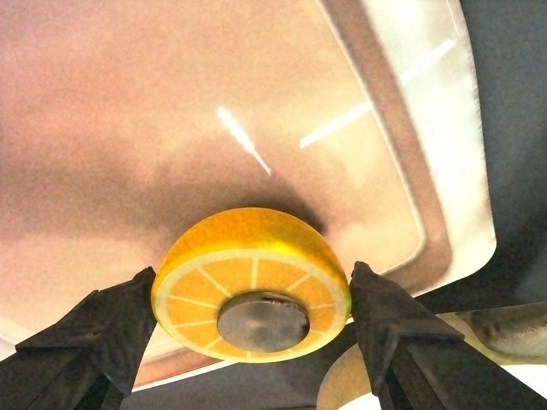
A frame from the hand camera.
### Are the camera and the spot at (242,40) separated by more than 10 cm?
No

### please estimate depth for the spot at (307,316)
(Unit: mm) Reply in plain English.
Looking through the camera, the spot at (307,316) is about 79 mm away.

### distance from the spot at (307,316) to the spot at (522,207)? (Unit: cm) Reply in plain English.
The distance from the spot at (307,316) to the spot at (522,207) is 7.6 cm.

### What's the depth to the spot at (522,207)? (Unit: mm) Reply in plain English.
The distance from the camera to the spot at (522,207) is 98 mm.

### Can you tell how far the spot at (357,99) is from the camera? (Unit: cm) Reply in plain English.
The spot at (357,99) lies at roughly 7.6 cm from the camera.

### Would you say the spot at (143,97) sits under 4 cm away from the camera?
No

